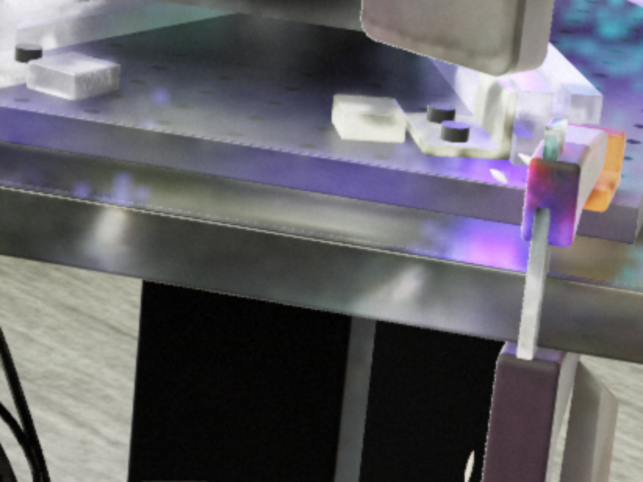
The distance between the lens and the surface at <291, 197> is 31.8 inches.
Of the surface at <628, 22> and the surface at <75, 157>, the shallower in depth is the surface at <75, 157>.
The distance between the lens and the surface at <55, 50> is 36.2 inches.
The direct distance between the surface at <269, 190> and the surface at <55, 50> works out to 5.7 inches.
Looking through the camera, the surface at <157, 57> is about 36.5 inches away.
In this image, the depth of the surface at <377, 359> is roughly 55.5 inches.
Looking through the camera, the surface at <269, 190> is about 32.0 inches away.
